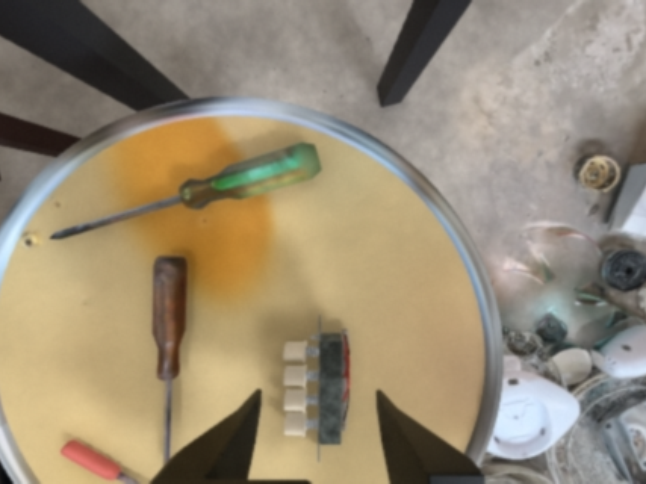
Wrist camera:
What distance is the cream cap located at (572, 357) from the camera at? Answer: 29.9 inches
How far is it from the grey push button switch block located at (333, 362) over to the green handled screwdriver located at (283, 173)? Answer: 5.0 inches
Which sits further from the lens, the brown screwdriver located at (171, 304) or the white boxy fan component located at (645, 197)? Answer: the white boxy fan component
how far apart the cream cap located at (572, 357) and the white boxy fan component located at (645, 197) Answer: 17.1 inches
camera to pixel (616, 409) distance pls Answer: 31.2 inches
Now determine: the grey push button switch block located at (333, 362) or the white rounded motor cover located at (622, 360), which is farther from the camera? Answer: the white rounded motor cover
